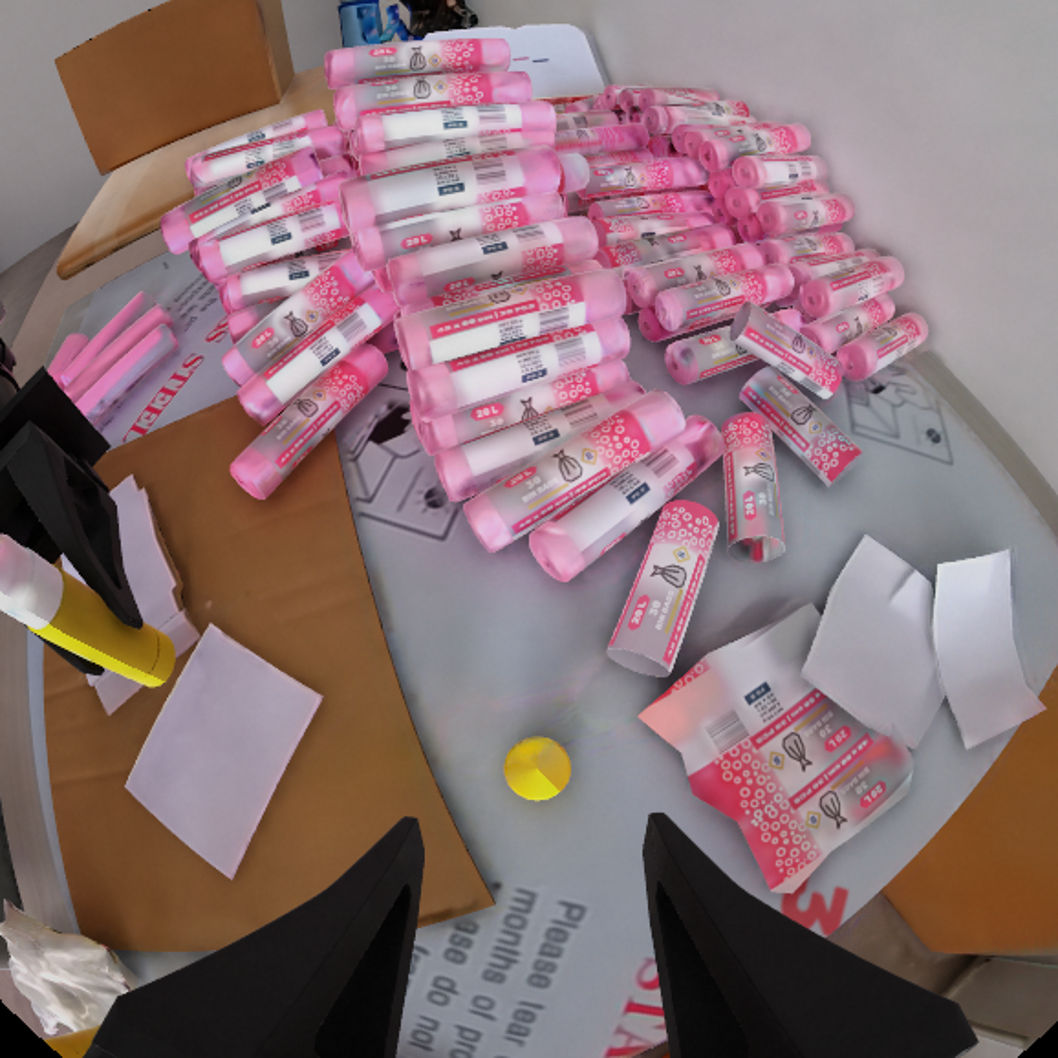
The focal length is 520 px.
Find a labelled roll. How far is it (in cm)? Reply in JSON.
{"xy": [619, 500], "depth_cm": 24.7}
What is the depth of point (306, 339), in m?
0.293
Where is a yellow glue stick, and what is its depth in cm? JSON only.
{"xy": [119, 652], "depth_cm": 13.6}
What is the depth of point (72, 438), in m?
0.168
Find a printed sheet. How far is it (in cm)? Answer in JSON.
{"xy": [826, 762], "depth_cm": 18.4}
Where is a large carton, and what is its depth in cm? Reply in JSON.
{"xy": [226, 72], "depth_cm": 56.4}
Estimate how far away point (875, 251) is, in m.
0.361
